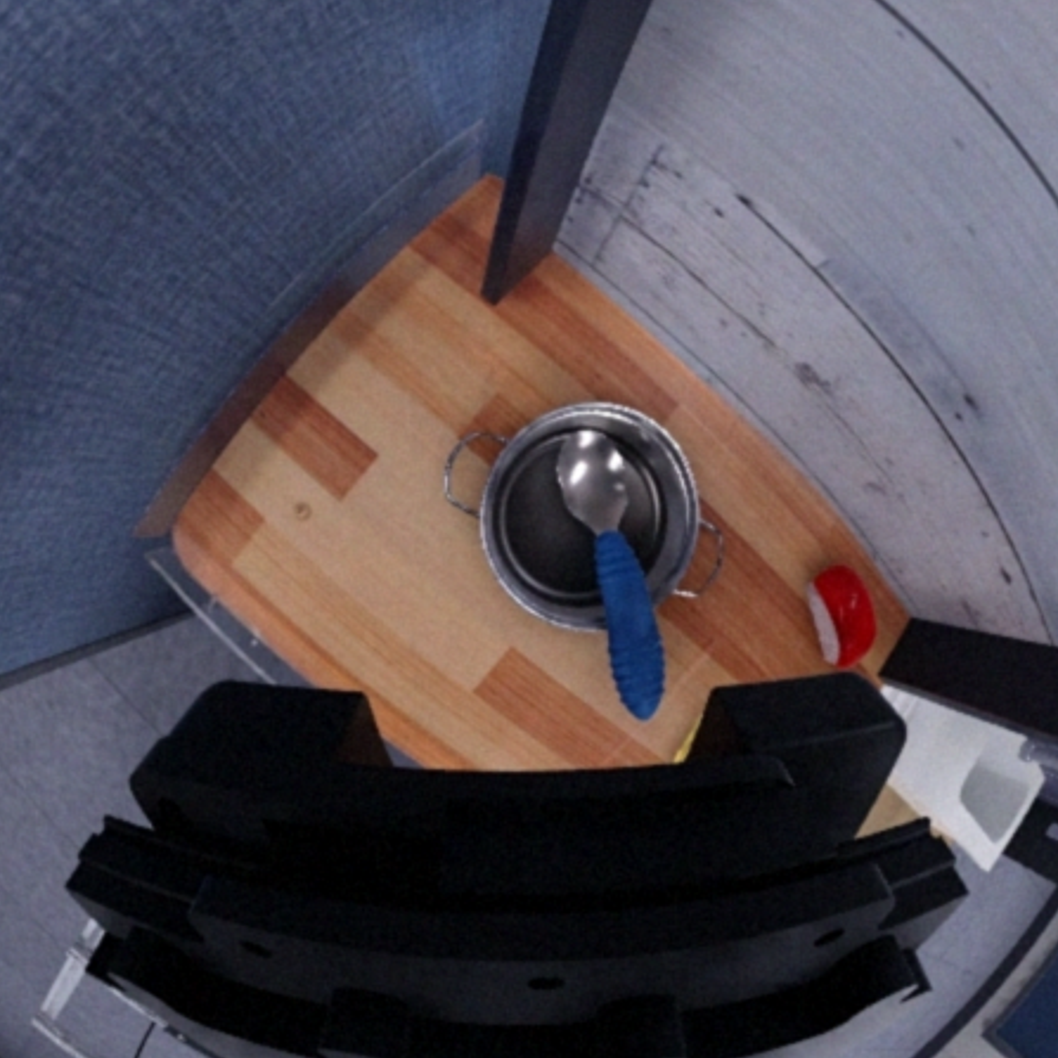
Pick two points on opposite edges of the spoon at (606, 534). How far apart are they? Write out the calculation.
Physical size ≈ 13.5 cm
Edge pixels: (580, 430), (651, 716)
Size in the image = √((651 − 580)² + (716 − 430)²) = 295 px
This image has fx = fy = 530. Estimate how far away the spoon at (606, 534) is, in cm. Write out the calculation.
Distance from the camera = focal length × physical size / size in the image = 530 × 13.5 / 295 = 24.3 cm
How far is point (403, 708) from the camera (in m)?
0.246
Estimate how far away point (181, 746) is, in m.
0.038
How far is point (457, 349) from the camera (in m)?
0.249
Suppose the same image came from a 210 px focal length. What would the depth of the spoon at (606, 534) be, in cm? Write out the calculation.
Distance from the camera = focal length × physical size / size in the image = 210 × 13.5 / 295 = 9.6 cm
